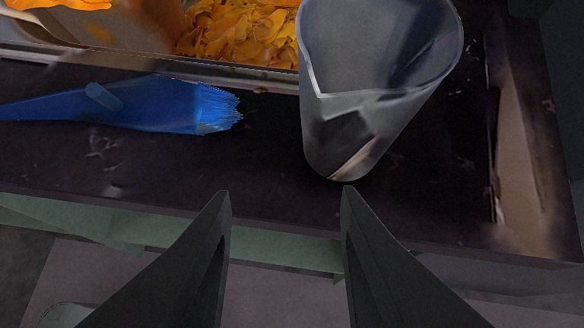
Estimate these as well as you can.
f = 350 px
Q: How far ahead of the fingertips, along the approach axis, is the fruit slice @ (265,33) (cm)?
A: Approx. 36.9 centimeters
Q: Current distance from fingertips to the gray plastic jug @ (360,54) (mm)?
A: Approx. 187 millimeters
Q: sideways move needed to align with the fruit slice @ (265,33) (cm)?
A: 3.3 centimeters to the left
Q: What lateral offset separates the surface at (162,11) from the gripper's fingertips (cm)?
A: 16.6 centimeters to the left
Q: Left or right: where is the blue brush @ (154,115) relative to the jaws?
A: Left
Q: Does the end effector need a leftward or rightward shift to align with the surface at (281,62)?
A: Left
